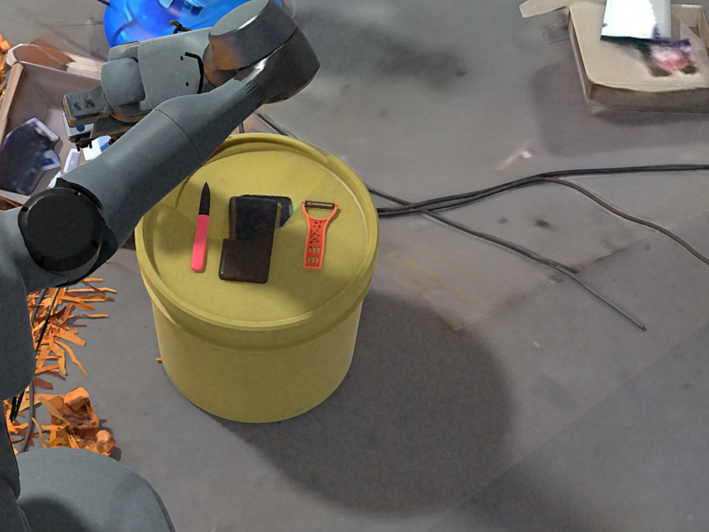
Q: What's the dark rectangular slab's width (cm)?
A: 7 cm
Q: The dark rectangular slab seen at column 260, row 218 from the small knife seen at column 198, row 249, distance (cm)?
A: 10 cm
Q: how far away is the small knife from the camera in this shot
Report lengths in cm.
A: 309 cm
